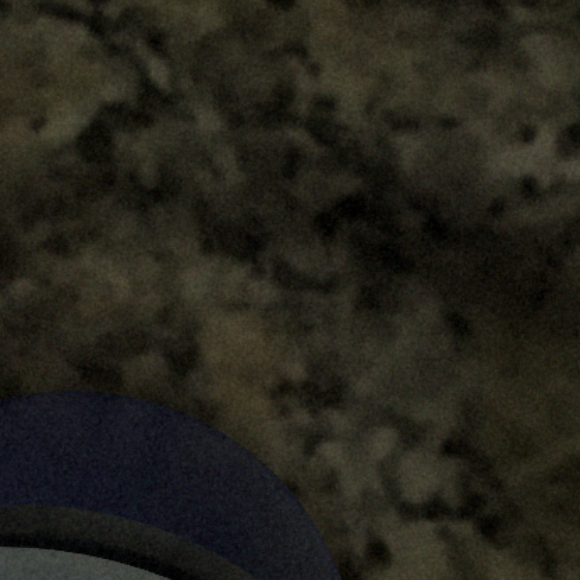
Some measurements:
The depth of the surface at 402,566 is 7.8in.
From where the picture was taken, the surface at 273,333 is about 7.6in away.
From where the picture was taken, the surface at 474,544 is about 7.8in away.
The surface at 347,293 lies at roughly 7.6in from the camera.
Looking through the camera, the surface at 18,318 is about 7.6in away.
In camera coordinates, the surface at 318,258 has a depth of 7.6in.
